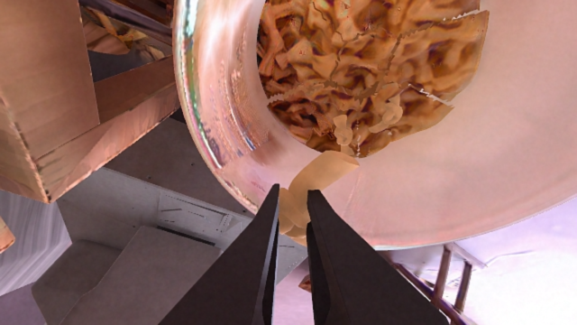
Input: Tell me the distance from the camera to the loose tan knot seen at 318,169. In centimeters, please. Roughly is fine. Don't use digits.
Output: nine centimetres
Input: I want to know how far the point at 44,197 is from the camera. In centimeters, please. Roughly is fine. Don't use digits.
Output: ten centimetres
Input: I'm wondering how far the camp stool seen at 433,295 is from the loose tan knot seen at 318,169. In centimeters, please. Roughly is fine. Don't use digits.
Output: ninety-one centimetres
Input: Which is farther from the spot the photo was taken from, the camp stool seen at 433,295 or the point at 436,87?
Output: the camp stool seen at 433,295
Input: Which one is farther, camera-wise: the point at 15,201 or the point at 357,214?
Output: the point at 15,201
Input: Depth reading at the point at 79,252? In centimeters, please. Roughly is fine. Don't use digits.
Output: forty-seven centimetres
